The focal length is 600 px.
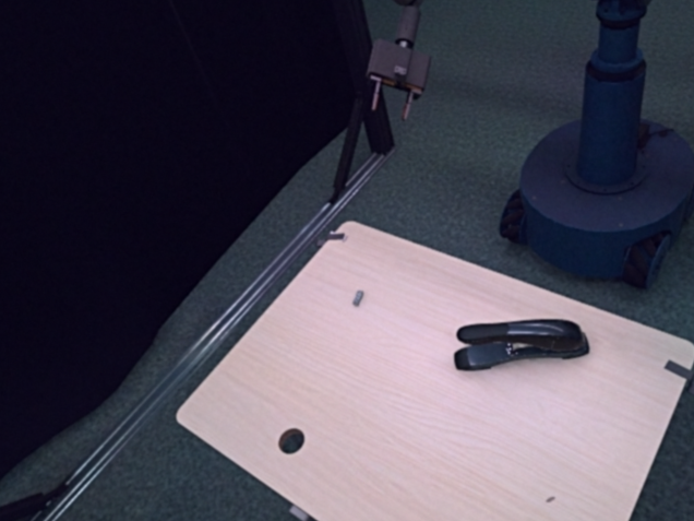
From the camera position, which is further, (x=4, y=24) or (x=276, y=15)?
(x=276, y=15)

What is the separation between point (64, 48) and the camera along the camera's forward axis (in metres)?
1.732

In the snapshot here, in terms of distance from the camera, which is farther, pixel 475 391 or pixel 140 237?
pixel 140 237

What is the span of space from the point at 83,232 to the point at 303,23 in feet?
3.957

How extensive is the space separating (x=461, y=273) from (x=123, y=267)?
1284 mm

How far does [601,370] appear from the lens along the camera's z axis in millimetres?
1054

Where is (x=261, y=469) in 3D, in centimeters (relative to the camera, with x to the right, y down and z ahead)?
(-15.3, 37.5, 108.9)

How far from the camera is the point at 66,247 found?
186.7 cm

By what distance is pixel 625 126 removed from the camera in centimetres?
171.0

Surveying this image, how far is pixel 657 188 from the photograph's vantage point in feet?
5.975

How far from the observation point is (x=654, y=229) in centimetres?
176.4

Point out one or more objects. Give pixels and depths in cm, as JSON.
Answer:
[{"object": "stapler", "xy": [563, 345], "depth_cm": 106.0}]

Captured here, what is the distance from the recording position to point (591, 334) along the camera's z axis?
1.105 meters

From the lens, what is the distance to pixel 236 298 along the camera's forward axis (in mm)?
2283

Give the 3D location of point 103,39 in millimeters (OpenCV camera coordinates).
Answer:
(-720, -652, 1811)

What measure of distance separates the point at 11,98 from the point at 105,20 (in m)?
0.369

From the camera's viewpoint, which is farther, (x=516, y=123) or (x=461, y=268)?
(x=516, y=123)

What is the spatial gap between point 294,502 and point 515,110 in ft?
7.011
